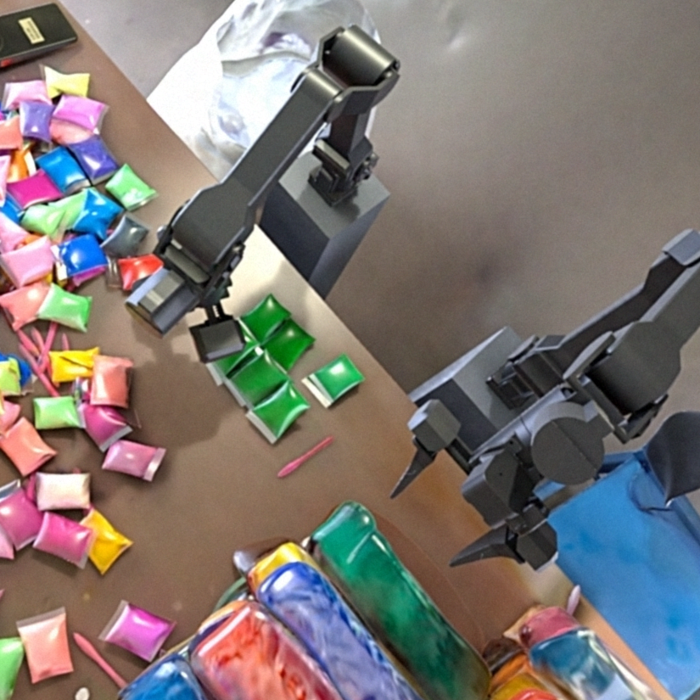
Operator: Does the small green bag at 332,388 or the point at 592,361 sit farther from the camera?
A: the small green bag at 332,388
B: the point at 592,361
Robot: A
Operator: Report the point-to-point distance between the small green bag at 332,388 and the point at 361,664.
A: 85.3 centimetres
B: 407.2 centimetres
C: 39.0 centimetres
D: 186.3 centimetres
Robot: C
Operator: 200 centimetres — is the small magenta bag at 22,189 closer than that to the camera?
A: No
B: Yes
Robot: B
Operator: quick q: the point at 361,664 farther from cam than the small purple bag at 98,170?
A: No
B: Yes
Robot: A
